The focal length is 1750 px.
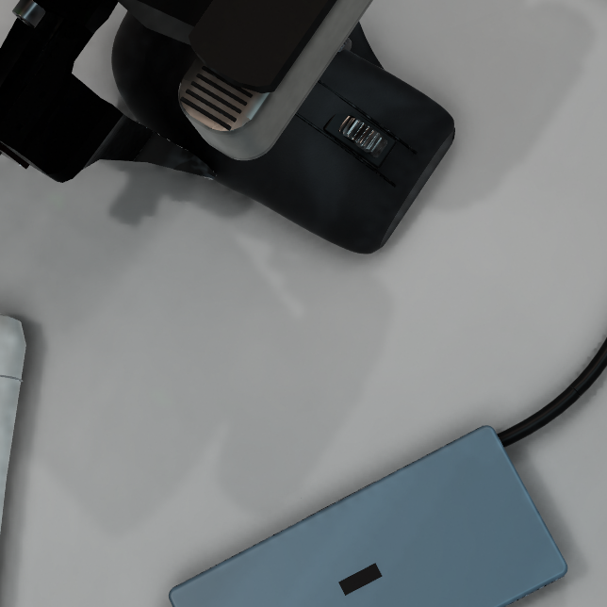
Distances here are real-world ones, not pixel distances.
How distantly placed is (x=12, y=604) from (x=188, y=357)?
0.107m

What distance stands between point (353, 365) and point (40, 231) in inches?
4.95

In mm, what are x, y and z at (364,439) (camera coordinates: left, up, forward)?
(-21, -47, 610)

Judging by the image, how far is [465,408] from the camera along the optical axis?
23.91 inches

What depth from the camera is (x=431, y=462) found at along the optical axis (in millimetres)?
588

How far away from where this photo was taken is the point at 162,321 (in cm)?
62.6

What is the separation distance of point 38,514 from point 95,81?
0.160 metres

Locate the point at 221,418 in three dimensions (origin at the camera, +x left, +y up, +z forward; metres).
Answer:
(0.029, -0.040, 0.617)

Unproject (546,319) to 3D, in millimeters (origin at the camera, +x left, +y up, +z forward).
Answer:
(-84, -6, 610)

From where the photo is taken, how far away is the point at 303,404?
0.614 meters

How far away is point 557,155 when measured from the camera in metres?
0.620

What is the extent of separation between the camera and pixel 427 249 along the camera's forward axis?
619 millimetres

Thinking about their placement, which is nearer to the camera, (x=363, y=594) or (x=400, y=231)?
(x=363, y=594)

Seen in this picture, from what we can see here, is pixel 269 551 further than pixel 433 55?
No

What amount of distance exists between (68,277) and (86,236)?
0.017 meters

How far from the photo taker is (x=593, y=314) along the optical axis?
1.995 ft

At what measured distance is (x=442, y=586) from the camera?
580 millimetres

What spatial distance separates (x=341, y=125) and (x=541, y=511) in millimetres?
148

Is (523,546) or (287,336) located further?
(287,336)

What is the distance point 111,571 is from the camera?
61.2 centimetres

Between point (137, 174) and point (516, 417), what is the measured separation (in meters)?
0.163
